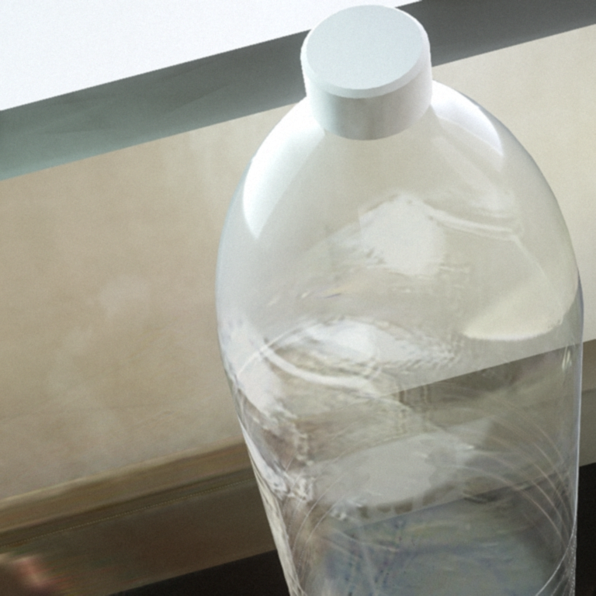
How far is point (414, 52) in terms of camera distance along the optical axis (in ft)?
1.267

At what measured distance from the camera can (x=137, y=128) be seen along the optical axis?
0.513 m

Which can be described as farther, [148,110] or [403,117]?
[148,110]

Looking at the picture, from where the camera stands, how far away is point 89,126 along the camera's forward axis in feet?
1.692

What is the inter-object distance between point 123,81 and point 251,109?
1.80 inches

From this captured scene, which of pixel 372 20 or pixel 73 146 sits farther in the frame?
pixel 73 146

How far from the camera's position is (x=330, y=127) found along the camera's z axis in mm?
396

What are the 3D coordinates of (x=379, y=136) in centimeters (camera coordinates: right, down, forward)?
(2.0, -3.9, 39.3)

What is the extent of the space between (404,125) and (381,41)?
0.021 m

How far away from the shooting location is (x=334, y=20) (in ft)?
1.299

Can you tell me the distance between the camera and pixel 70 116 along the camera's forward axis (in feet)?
1.705

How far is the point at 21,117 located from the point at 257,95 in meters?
0.076

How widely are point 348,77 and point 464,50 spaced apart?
0.455 feet

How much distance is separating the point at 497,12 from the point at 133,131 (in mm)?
122

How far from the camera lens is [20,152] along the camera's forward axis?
0.513 meters

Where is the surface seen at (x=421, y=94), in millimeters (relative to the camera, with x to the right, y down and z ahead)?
(30, -49, 391)

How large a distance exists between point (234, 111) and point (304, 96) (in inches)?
0.88

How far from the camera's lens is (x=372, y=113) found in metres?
0.386

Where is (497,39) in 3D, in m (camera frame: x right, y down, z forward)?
(0.063, -0.081, 0.515)

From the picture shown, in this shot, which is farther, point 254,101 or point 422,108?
point 254,101

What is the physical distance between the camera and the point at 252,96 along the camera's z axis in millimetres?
514
